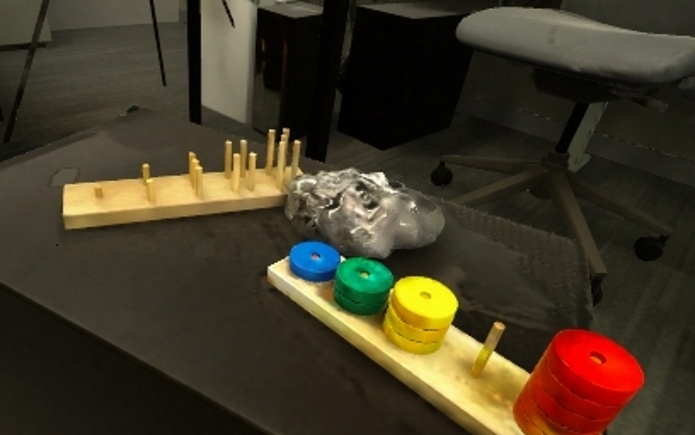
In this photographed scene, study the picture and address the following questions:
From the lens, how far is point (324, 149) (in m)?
1.17

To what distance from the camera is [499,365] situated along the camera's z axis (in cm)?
27.5

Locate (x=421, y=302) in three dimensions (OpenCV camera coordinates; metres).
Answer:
(0.040, 0.049, 0.263)

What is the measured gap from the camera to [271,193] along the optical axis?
0.40 meters

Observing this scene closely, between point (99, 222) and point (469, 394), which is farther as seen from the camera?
point (99, 222)

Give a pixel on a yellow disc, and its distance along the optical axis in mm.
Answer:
(411, 306), 259 mm

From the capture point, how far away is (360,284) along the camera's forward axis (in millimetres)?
284

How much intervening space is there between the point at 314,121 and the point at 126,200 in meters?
0.80

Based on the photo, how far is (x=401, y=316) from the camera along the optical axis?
0.858 feet

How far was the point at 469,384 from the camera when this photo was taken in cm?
25.8

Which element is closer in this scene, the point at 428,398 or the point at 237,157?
the point at 428,398

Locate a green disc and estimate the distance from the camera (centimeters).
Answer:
(356, 285), 28.2 centimeters

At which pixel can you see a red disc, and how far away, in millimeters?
(571, 345), 224 millimeters

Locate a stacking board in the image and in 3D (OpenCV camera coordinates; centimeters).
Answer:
(476,374), at (6.9, 8.8, 26.2)

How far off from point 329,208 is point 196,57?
3.791 feet

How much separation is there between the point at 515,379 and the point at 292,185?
0.22 metres

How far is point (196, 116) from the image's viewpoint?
4.617 feet

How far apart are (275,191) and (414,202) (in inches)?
4.80

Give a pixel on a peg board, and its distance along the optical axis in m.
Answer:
[198, 191], 0.376 m

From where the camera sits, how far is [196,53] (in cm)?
131.3

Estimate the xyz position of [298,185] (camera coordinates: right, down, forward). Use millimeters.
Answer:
(-43, -27, 386)

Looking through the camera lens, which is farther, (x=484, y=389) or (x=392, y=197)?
(x=392, y=197)
